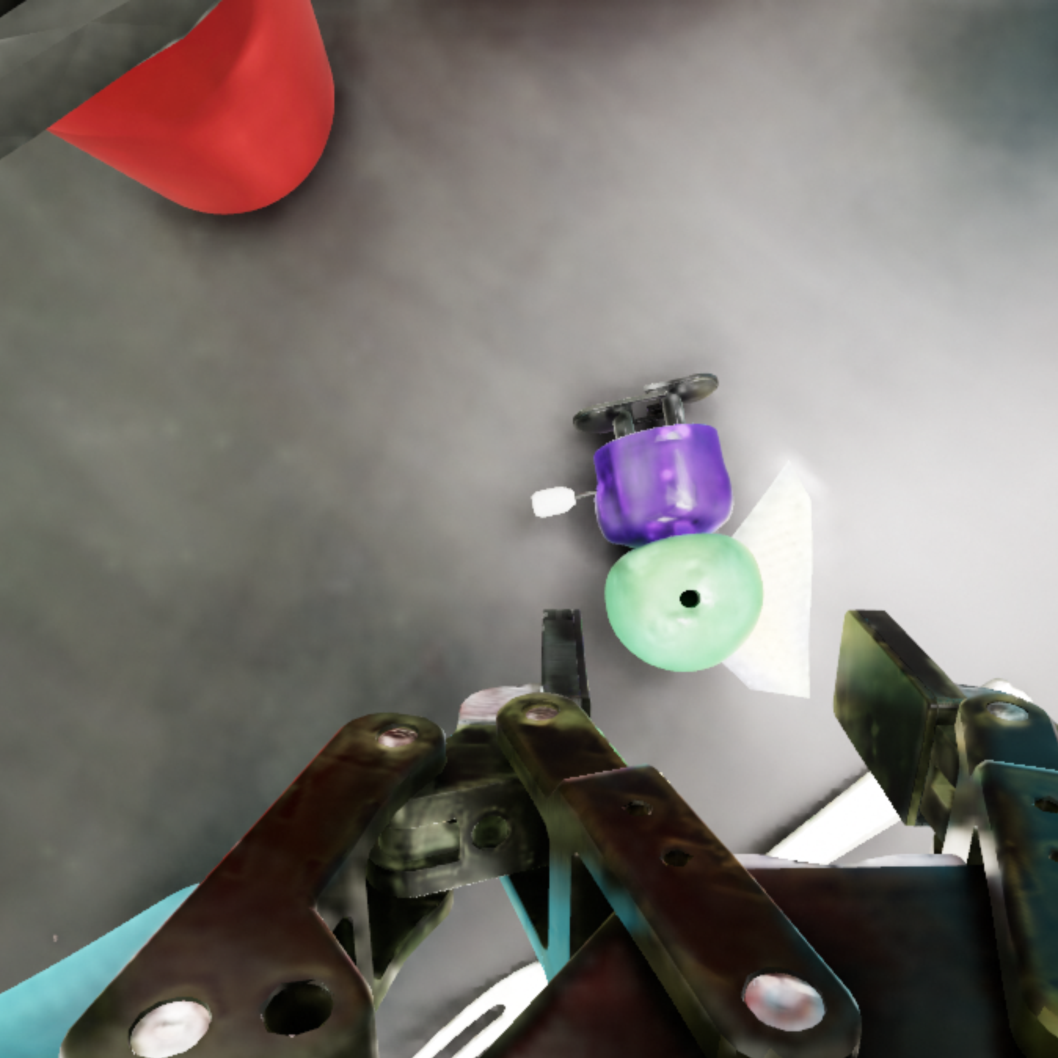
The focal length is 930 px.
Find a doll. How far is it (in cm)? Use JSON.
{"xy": [672, 507], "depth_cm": 19.4}
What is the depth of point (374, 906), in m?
0.120
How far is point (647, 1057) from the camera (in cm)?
7.4
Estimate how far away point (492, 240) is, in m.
0.215
